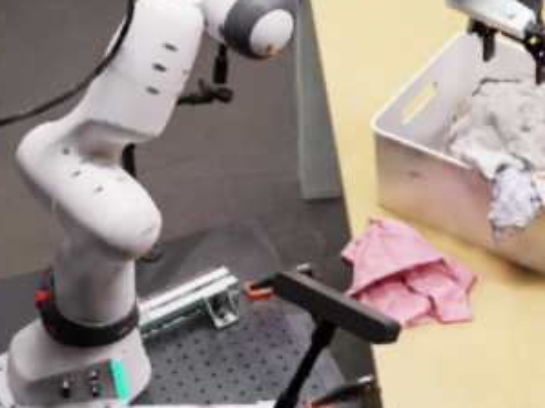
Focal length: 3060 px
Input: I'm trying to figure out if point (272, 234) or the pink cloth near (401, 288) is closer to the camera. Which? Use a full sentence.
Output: Weighing point (272, 234) against the pink cloth near (401, 288) for camera distance, the nearer is the pink cloth near (401, 288).
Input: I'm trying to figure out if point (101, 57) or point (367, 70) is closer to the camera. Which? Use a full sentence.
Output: Weighing point (101, 57) against point (367, 70) for camera distance, the nearer is point (367, 70).
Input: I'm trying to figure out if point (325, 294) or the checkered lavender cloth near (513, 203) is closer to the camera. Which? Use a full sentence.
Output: Weighing point (325, 294) against the checkered lavender cloth near (513, 203) for camera distance, the nearer is point (325, 294).
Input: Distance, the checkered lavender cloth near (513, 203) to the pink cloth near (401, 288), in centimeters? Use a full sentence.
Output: From the checkered lavender cloth near (513, 203) to the pink cloth near (401, 288) it is 21 centimeters.
